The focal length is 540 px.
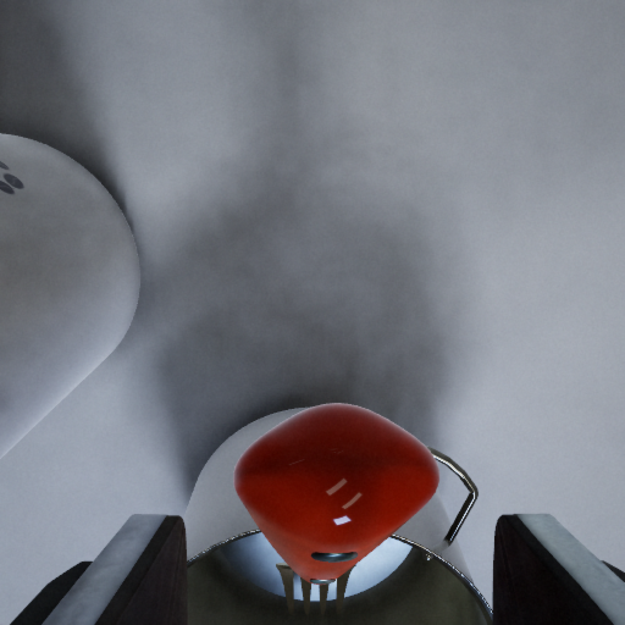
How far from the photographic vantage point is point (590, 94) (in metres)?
0.160

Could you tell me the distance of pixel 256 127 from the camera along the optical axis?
163 millimetres

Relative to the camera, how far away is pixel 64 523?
0.201 metres

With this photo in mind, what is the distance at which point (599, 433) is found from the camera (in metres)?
0.191

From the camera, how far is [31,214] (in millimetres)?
118

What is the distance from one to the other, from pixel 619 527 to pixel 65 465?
0.673ft

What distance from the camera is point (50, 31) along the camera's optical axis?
0.512ft

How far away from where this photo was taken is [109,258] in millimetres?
148

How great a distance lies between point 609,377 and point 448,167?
0.092 meters

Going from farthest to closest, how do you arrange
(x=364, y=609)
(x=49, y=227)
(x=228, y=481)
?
(x=364, y=609) → (x=228, y=481) → (x=49, y=227)

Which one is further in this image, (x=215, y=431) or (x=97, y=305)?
(x=215, y=431)

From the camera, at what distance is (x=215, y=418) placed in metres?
0.189

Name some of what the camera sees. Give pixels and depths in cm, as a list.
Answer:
- red-handled utensil [366,479]: 4.3 cm

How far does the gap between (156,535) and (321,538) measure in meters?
0.029

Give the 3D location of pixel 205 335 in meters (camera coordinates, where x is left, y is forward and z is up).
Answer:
(0.036, 0.181, -0.008)

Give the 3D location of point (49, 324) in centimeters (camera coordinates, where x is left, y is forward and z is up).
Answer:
(5.5, 11.3, -0.2)

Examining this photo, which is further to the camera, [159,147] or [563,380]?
[563,380]

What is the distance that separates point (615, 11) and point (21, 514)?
257mm
